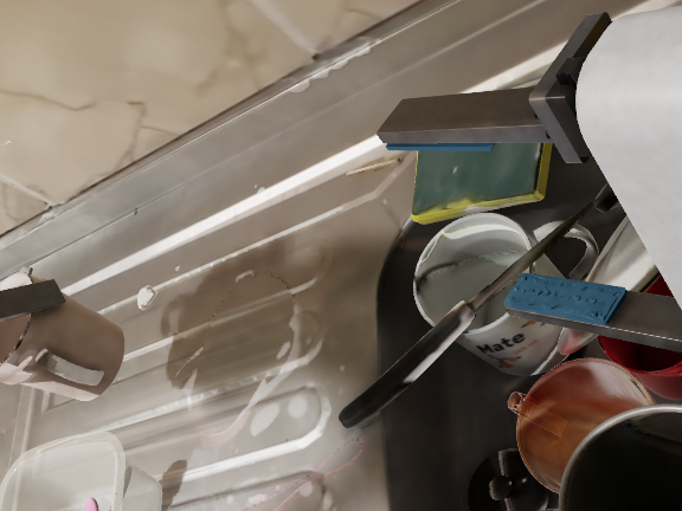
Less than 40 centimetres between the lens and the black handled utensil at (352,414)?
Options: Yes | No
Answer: No
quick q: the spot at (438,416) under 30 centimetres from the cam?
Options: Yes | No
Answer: No
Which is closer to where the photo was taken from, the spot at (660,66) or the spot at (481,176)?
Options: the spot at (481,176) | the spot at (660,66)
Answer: the spot at (660,66)
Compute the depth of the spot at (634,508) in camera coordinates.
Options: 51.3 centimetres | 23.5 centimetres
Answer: 51.3 centimetres
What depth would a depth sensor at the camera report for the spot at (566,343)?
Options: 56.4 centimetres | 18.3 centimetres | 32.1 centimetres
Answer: 56.4 centimetres
